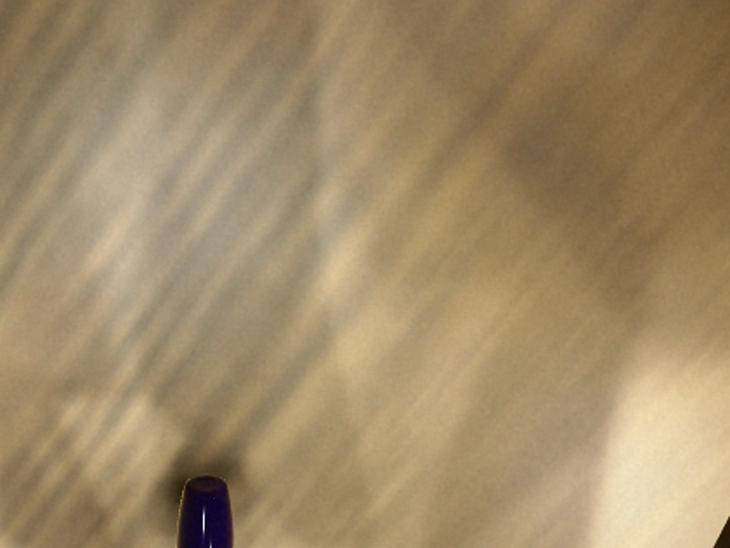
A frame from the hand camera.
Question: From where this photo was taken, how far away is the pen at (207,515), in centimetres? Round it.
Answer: 15 centimetres

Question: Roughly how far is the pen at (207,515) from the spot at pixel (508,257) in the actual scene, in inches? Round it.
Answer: 2 inches

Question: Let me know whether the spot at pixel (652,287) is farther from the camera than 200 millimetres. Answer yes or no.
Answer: no

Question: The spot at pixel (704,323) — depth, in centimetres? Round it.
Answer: 16 centimetres

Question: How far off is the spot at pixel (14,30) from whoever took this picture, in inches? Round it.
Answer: 5 inches

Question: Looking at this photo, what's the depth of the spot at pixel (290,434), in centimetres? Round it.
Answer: 16 centimetres

